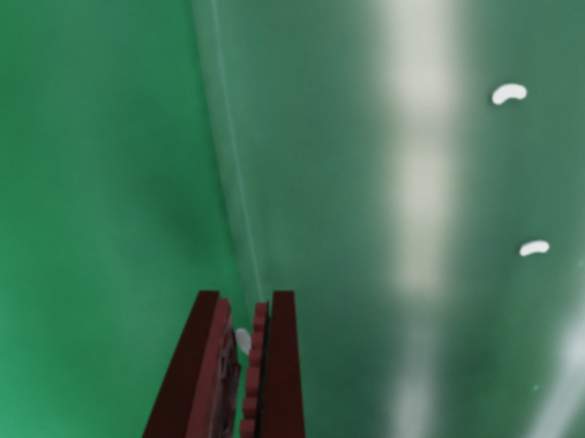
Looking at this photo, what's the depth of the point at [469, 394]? 121 millimetres.
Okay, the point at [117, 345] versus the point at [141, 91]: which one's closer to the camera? The point at [141, 91].
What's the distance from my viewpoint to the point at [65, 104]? 90 millimetres.
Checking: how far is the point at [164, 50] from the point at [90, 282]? 68 millimetres.
